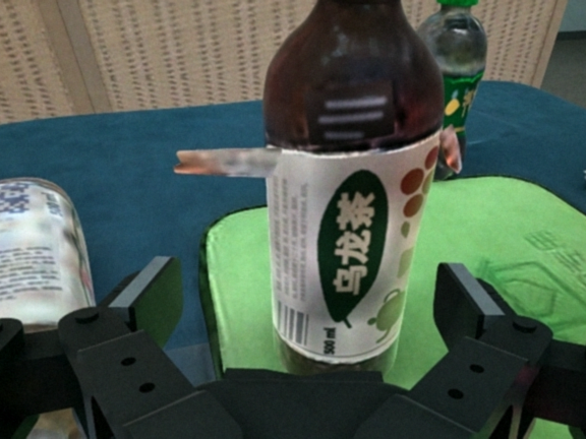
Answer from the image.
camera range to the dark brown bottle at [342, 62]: 129 millimeters.
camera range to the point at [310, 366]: 201 millimeters.
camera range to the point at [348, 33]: 131 millimeters.
